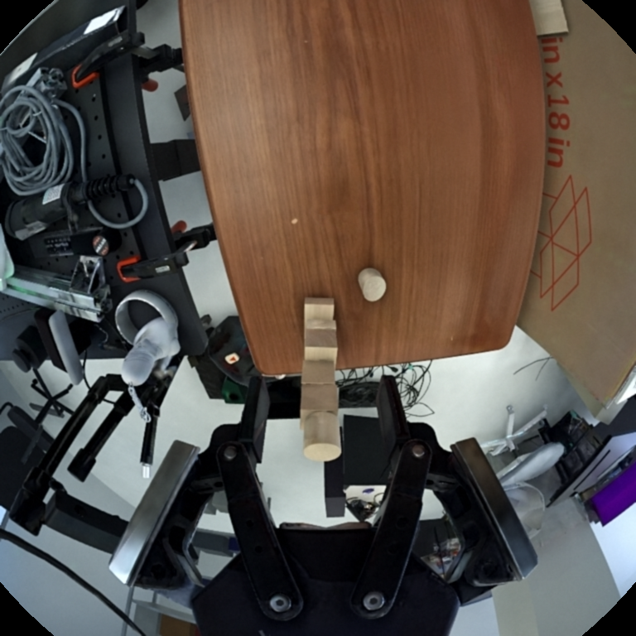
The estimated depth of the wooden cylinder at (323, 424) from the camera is 0.205 m.
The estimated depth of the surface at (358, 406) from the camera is 1.487 m.
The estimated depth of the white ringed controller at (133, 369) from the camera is 0.274 m.
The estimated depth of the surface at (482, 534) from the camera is 0.067 m.
